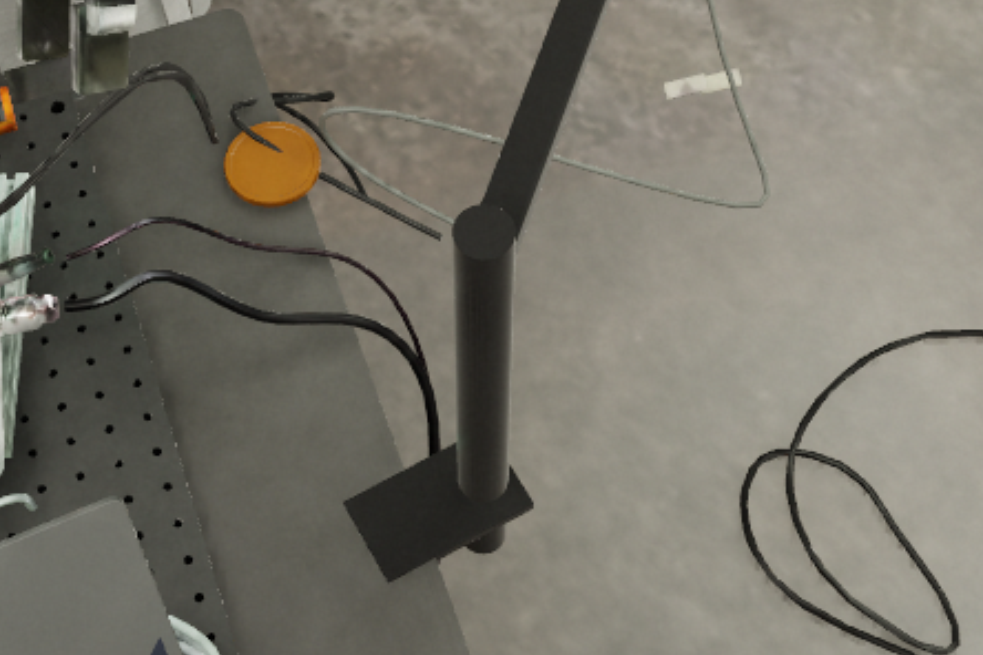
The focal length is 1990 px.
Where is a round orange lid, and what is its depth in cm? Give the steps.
Position in the image: (271, 180)
Endpoints: (223, 164), (320, 164)
Span in the image = 320 - 223 = 97 px
Actual span ≈ 6.8 cm
Distance from the camera = focal length · actual span / span in the image = 1990 · 6.8 / 97 = 139.5 cm
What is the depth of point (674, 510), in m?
2.139
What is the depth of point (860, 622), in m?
2.064
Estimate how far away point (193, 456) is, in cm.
128.4
